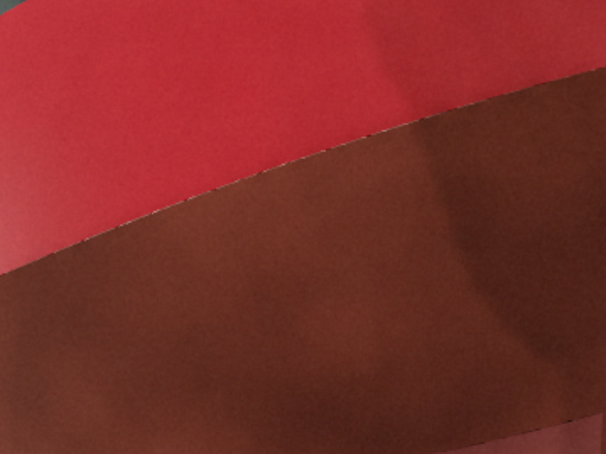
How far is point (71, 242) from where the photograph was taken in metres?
0.044

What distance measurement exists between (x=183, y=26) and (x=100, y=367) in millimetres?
30

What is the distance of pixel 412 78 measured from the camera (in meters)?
0.041

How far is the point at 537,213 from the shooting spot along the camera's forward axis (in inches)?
1.80

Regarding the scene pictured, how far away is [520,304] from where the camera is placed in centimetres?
4.9

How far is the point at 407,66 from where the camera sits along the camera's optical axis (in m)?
0.041

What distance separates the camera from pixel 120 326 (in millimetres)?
48

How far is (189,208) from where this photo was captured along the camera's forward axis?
0.044 meters

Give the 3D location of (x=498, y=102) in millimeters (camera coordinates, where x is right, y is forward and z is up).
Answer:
(15, 42, 10)

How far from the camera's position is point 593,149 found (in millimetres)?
44

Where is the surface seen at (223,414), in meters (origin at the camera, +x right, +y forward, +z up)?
(-0.007, 0.052, -0.017)

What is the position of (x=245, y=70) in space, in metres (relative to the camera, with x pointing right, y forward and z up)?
(-0.004, 0.040, 0.011)

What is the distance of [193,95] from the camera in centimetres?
4.1

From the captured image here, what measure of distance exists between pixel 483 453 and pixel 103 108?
49mm

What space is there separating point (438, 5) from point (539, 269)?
0.077ft
